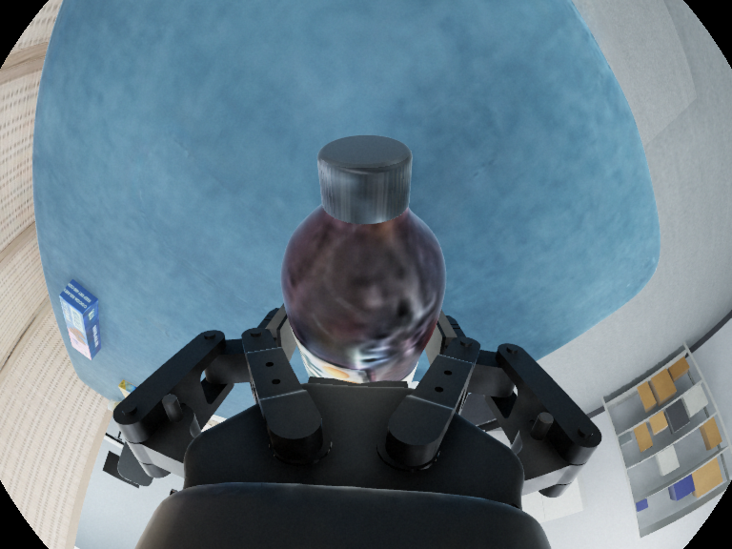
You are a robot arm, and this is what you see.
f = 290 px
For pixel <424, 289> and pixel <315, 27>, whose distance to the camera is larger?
pixel <315, 27>
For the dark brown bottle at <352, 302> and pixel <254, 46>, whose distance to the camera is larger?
pixel <254, 46>
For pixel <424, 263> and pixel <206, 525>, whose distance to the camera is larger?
pixel <424, 263>
